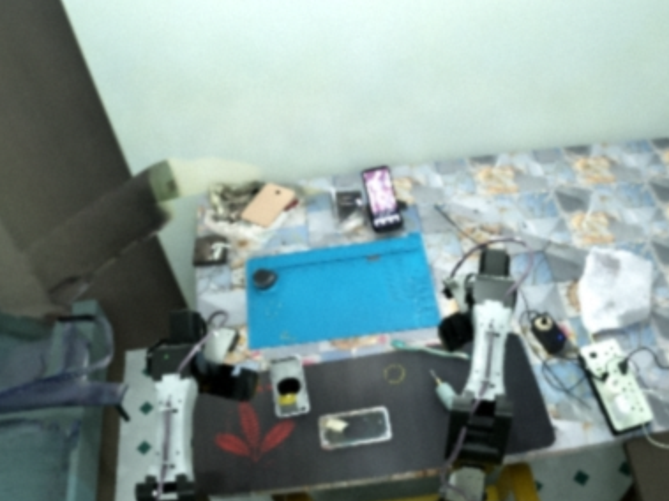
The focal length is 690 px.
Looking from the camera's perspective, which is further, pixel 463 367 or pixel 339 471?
pixel 463 367

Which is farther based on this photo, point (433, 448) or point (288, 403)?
point (288, 403)

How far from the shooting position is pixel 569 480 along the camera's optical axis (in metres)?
2.059

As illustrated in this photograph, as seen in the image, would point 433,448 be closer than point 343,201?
Yes

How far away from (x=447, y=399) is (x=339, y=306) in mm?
379

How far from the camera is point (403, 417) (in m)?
1.478

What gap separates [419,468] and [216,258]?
2.546ft

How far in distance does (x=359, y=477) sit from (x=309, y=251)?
0.651m

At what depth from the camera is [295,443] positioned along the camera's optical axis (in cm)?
145.9

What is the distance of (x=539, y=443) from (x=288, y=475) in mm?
544

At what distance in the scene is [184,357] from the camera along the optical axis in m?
1.065

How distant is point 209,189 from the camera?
1.975 meters

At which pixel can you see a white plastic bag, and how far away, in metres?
[622,274], 1.597 metres

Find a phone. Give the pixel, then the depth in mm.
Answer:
(382,193), 1800 mm

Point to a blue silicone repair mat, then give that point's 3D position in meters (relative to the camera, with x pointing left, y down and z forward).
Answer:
[336,309], at (-0.005, 0.145, 1.692)

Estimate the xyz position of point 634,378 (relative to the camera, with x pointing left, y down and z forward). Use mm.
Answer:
(-683, 277, 1446)

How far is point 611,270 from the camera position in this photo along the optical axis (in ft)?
5.302

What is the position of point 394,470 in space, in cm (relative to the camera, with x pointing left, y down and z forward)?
(-13.0, 45.9, 139.6)

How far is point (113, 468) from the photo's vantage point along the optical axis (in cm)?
219.8

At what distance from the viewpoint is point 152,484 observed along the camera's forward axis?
93.5cm
